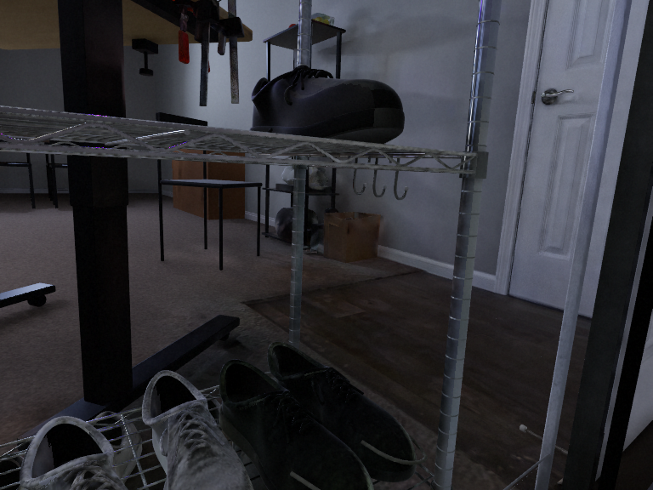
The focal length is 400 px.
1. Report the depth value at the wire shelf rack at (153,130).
Around 0.310 m
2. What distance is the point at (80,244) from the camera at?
Around 0.747 m
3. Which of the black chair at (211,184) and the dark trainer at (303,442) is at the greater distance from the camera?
The black chair
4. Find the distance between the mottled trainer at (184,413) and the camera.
Around 0.501 m
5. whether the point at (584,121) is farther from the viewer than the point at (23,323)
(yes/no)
Yes
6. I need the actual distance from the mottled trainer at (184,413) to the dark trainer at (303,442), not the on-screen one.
Around 0.154 m
